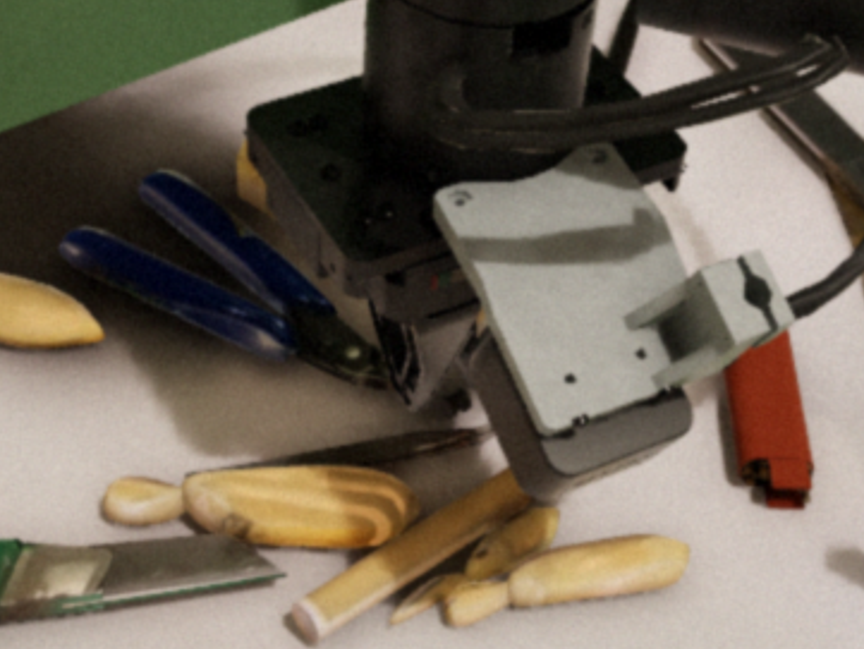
The width across the grooved wooden carving at pixel x=283, y=506 works out to twenty-one millimetres.
End to end, the grooved wooden carving at pixel x=283, y=506 spans about eighty-nine millimetres.
From the viewpoint of this photo, the grooved wooden carving at pixel x=283, y=506 is five hundred nine millimetres away.
From where the picture was taken, the blue handled cutting pliers at pixel x=309, y=319 is about five hundred seventy-four millimetres away.
